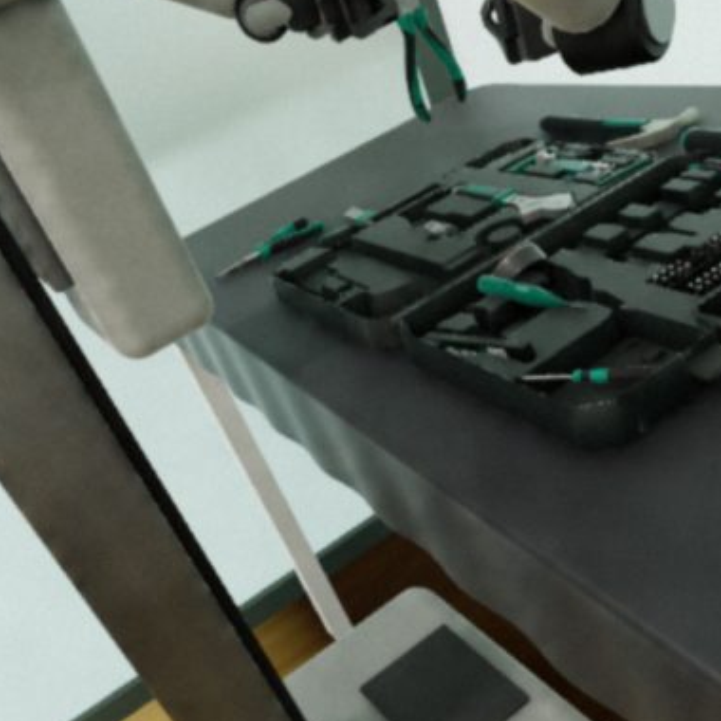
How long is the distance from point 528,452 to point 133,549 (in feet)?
1.39

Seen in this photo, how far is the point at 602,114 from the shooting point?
121.3 centimetres

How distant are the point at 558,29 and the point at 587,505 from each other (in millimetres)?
295

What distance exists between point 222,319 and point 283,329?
0.11 metres

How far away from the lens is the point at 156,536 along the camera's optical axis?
2.923 ft

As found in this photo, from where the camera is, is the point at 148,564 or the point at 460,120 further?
the point at 460,120

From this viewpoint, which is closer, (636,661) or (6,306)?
(636,661)

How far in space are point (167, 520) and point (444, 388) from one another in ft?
1.05

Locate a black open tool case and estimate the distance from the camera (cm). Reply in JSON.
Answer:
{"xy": [611, 238], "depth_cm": 80.8}

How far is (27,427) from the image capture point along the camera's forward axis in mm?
813

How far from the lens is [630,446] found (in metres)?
0.60

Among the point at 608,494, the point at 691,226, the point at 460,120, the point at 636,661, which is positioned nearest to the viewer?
the point at 636,661

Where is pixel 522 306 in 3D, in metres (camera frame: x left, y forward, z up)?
(-0.137, 0.789, 0.045)

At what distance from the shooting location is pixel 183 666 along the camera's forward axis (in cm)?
93.8

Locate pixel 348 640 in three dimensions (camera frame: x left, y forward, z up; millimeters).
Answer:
(17, 1343, -406)

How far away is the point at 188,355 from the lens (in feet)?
4.59

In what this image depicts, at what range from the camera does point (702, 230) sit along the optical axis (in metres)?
0.76

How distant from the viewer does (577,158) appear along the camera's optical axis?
1.02m
